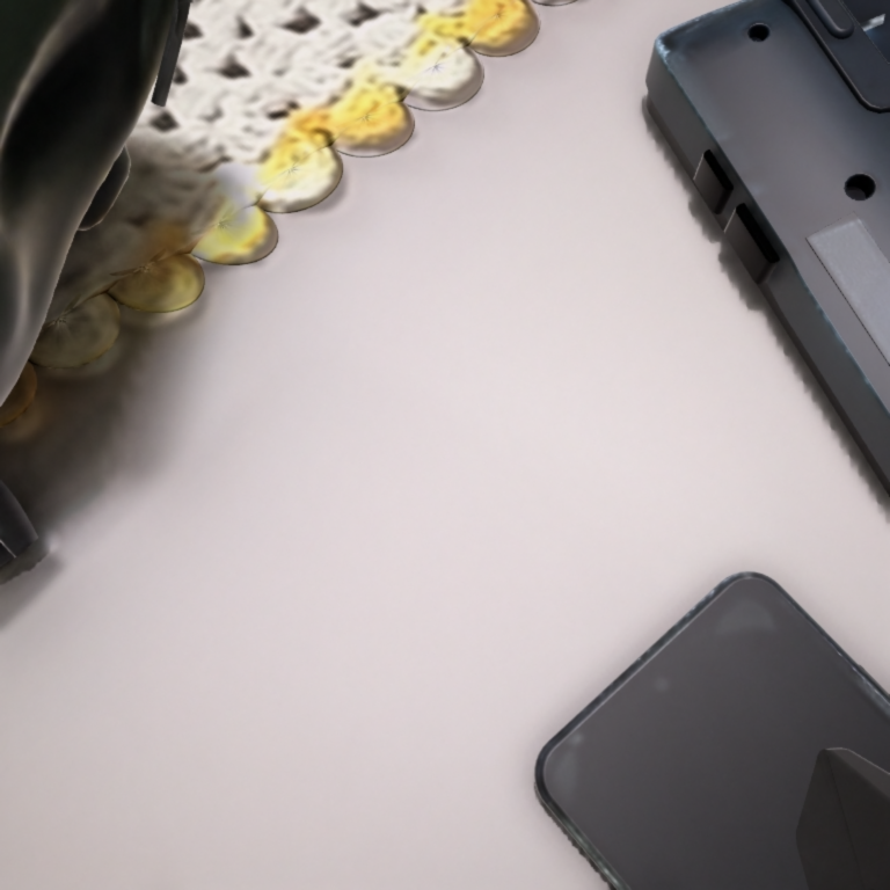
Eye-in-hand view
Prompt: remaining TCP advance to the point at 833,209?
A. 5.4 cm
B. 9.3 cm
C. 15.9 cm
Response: C

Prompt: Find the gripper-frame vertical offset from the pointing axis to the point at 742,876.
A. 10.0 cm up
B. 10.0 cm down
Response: B

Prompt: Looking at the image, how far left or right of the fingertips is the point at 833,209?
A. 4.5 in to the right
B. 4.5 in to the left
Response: A

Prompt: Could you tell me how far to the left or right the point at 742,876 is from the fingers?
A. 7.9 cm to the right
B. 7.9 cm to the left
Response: A

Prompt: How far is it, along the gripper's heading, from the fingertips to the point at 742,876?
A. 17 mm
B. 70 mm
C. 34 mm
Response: B

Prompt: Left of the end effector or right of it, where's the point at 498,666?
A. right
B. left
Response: A

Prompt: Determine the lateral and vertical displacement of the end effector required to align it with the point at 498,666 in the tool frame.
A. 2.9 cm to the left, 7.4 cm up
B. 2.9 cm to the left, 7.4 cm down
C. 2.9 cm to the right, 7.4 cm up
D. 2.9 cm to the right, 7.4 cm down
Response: D

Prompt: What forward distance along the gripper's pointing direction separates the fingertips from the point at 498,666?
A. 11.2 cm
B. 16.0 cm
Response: A

